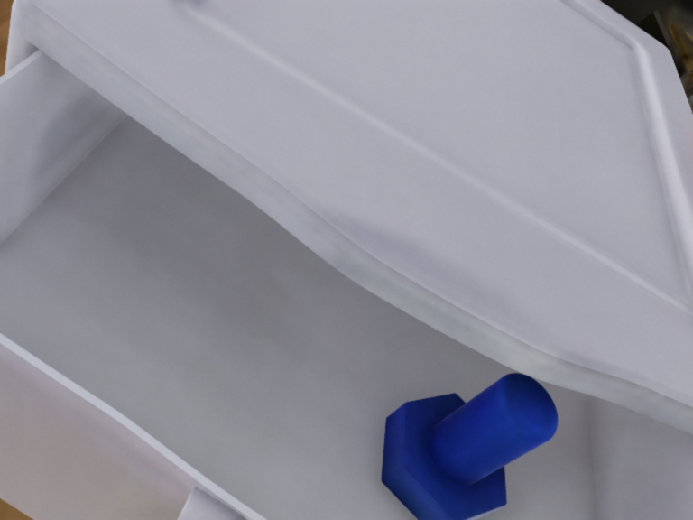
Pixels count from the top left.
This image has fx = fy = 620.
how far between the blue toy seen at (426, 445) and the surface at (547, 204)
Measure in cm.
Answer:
About 9.4 centimeters.
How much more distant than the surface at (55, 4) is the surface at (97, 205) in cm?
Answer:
Close to 7.4 centimeters.
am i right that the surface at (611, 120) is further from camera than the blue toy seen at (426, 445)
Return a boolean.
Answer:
true
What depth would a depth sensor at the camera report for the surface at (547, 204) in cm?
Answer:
21.8 centimeters, roughly.
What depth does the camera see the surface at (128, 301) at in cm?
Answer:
21.0 centimeters from the camera.
